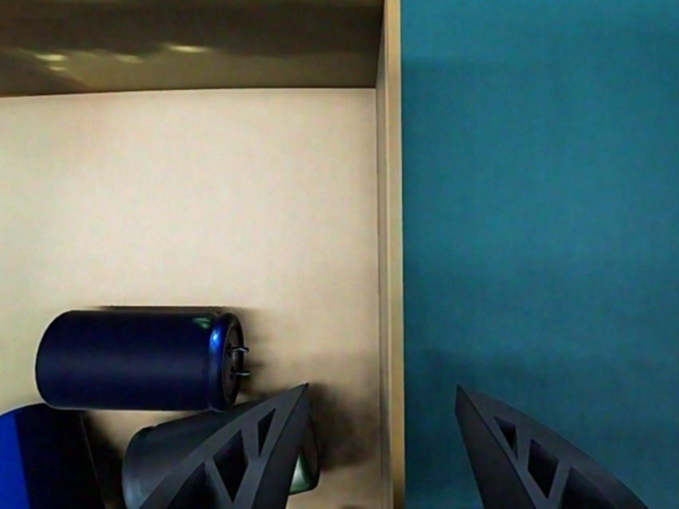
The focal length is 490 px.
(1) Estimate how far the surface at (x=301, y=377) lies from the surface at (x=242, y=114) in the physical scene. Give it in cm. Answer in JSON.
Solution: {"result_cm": 10.7}
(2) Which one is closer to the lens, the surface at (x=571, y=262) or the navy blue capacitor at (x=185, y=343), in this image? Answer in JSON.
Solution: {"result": "navy blue capacitor at (x=185, y=343)"}
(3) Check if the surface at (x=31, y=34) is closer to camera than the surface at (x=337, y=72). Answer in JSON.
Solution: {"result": true}
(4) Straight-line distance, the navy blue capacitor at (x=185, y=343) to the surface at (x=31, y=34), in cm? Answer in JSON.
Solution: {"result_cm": 10.2}
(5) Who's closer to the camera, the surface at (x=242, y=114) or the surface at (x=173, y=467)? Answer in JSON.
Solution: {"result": "surface at (x=173, y=467)"}
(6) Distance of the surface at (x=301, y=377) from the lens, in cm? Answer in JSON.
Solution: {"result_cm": 19.7}
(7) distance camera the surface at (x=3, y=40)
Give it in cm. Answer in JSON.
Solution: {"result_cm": 14.6}
